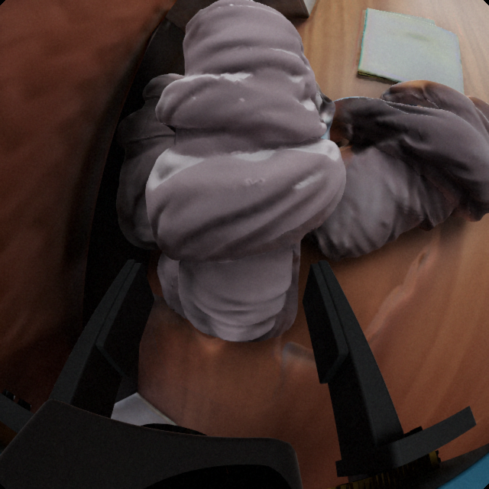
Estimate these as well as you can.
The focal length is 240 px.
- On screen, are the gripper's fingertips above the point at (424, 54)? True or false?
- False.
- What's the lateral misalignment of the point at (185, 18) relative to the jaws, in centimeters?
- Left: 4.7 cm.
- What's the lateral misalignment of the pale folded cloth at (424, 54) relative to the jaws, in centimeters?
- Right: 11.5 cm.
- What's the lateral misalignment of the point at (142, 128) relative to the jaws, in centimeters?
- Left: 4.6 cm.
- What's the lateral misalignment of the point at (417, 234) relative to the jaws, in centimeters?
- Right: 9.3 cm.
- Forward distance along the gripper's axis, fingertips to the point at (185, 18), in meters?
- Around 0.163 m.
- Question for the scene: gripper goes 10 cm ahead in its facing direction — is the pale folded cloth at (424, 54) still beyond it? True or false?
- False.
